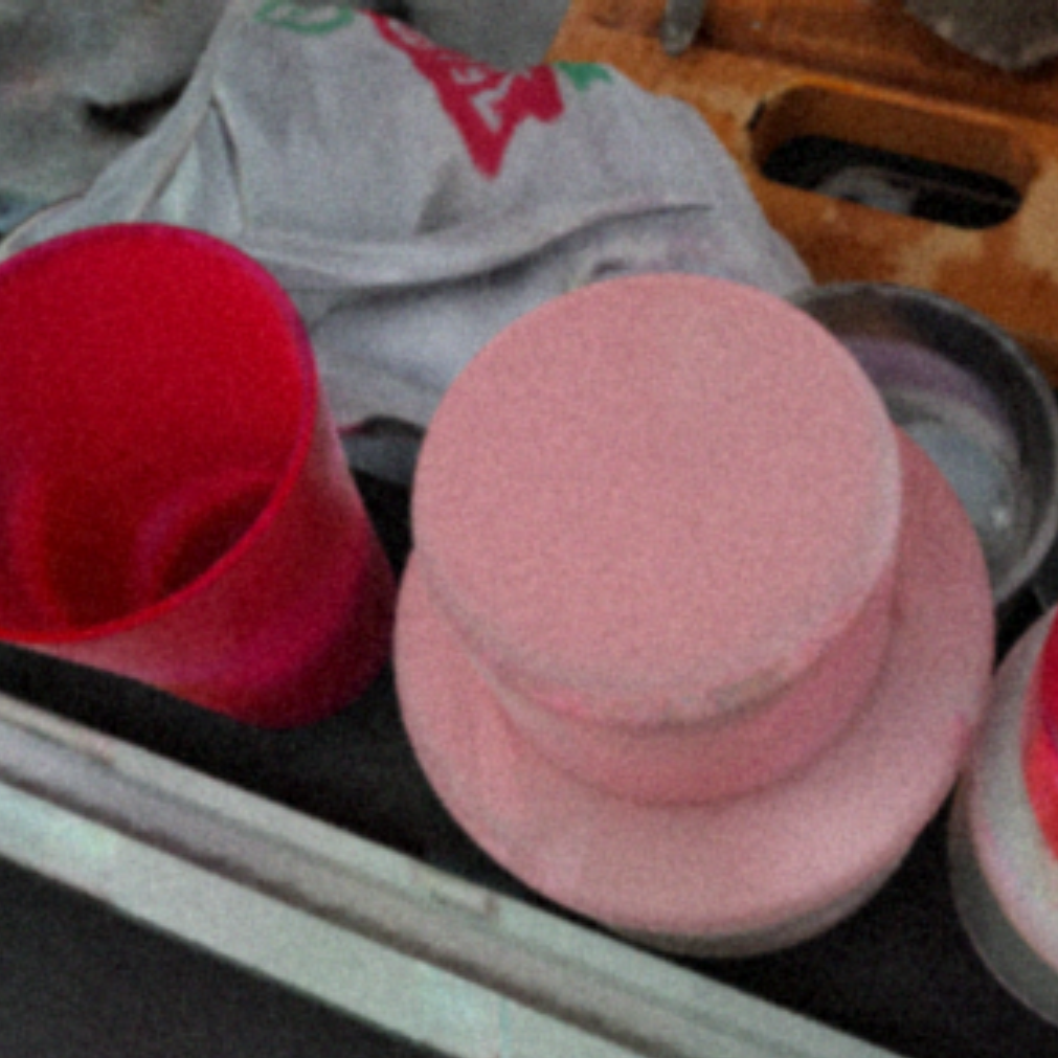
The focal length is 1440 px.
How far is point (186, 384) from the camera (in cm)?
26.8
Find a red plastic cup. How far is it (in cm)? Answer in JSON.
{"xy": [111, 450], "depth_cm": 27.2}
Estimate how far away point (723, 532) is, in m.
0.165
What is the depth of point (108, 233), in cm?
23.5
